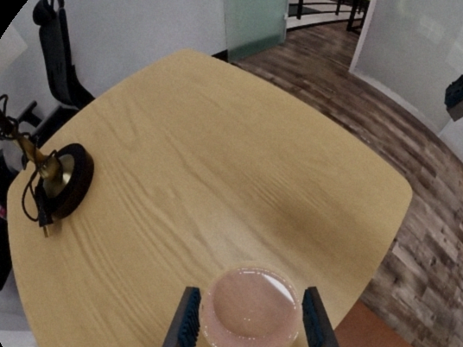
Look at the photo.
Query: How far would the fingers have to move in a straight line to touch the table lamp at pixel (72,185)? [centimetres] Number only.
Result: 28.1
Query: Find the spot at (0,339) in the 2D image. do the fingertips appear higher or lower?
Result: higher
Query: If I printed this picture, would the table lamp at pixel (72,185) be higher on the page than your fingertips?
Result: yes
